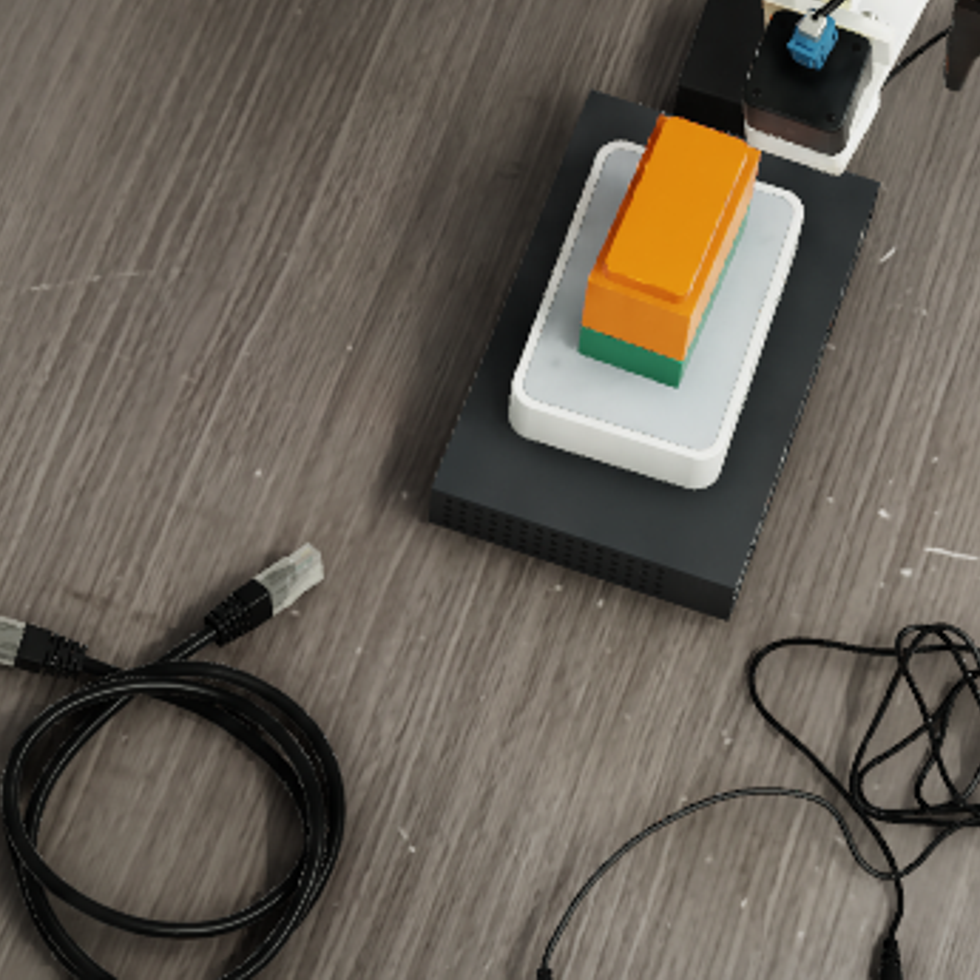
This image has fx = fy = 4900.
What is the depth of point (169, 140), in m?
1.617
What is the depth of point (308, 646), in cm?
152.5
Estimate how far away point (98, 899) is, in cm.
147.4
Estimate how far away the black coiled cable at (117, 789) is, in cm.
149.2
